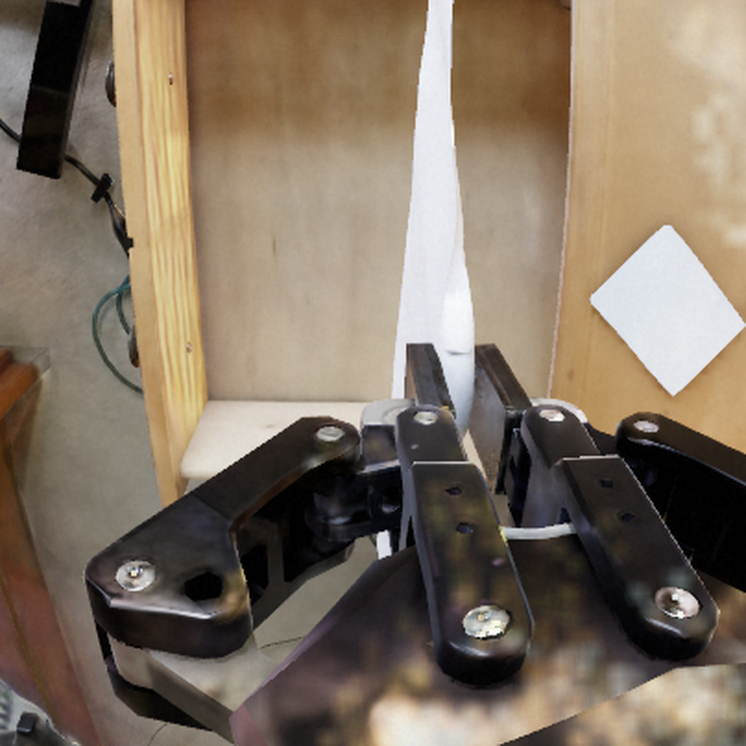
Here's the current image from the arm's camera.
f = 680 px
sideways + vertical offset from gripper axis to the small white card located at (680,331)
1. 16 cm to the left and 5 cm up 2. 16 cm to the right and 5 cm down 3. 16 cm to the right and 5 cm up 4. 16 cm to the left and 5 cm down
2. 16 cm to the right and 5 cm down
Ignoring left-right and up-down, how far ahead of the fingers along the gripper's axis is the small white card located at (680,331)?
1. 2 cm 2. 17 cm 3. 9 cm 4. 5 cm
2. 17 cm
